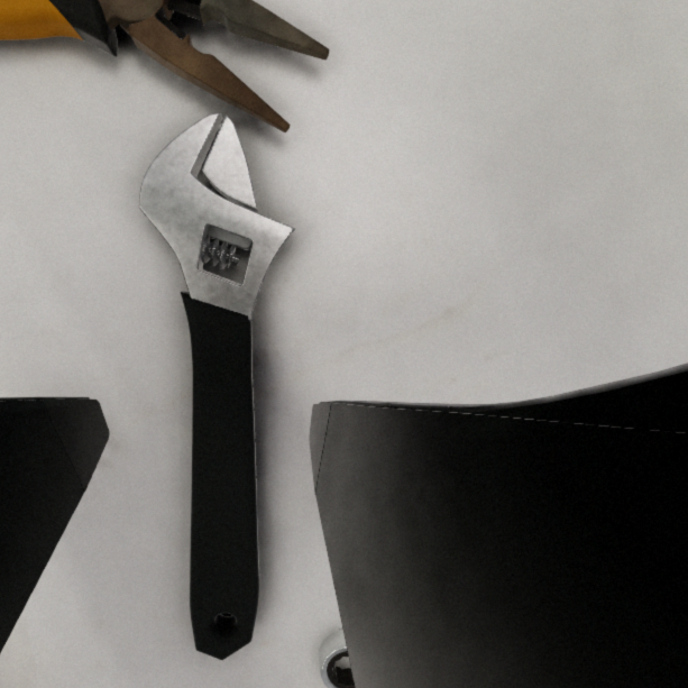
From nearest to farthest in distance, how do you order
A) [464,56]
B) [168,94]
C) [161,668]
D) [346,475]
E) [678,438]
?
[678,438] → [346,475] → [168,94] → [464,56] → [161,668]

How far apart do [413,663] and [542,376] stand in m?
0.134

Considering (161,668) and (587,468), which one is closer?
(587,468)

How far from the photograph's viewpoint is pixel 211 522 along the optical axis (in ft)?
0.424

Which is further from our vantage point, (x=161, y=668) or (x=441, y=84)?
(x=161, y=668)

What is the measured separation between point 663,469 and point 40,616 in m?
0.205

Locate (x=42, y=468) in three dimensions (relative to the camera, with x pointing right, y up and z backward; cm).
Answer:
(-5.3, -2.1, -5.4)

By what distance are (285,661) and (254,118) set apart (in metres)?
0.208

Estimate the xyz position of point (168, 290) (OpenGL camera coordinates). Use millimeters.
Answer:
(-66, 20, -117)

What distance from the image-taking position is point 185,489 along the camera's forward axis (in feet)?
0.442

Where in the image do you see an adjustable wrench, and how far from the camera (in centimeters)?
(227,319), 11.5 centimeters

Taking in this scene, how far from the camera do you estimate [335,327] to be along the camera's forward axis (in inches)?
5.29

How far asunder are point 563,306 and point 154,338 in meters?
0.147

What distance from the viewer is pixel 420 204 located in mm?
132

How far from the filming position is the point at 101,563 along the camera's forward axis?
13.3 centimetres

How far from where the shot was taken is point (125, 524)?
0.132 m

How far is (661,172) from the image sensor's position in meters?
0.150

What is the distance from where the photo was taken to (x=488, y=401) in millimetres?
154
